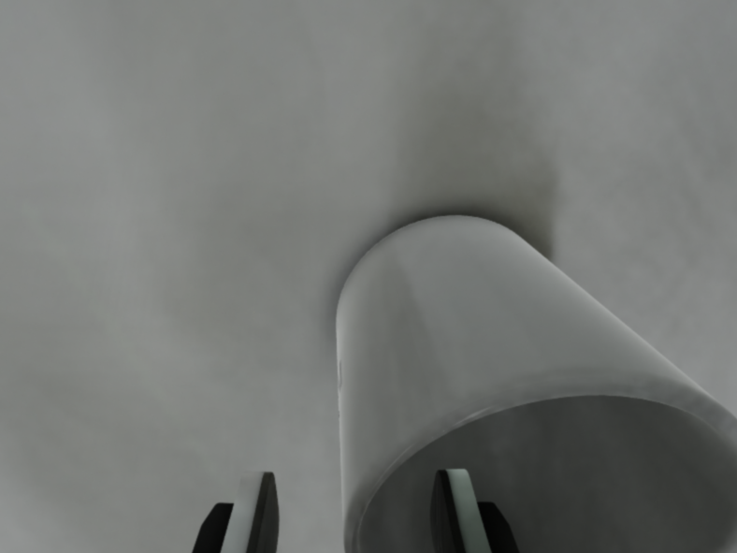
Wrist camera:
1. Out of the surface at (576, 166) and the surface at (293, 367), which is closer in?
surface at (576, 166)
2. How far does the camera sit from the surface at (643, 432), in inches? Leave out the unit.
4.4
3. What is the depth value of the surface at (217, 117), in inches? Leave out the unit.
5.2
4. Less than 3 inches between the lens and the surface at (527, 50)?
no
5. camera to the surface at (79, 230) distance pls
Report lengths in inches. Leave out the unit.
5.7
